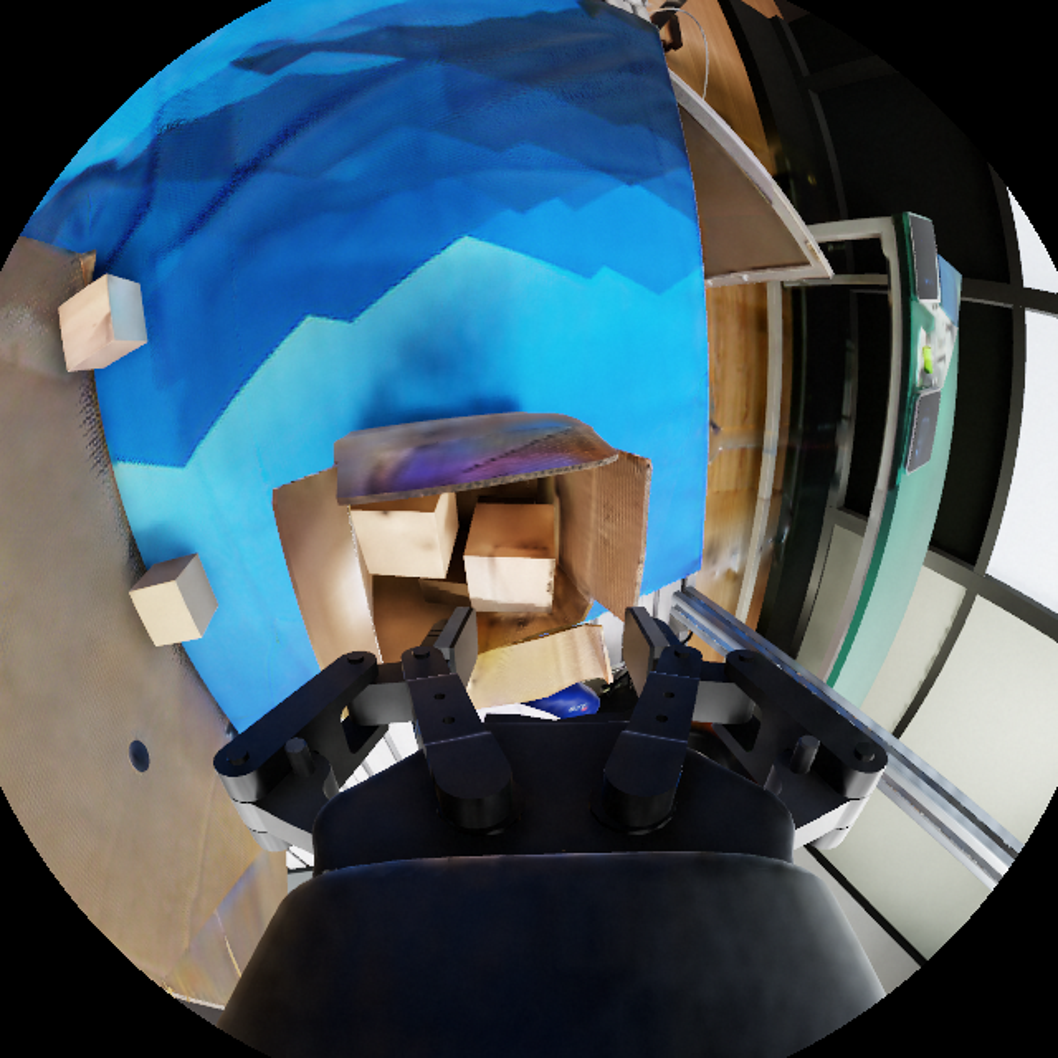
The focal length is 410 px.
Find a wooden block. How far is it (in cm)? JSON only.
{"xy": [519, 571], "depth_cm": 21.9}
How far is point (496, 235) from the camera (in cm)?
24.5
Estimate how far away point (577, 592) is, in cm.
24.5
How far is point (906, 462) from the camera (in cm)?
60.6
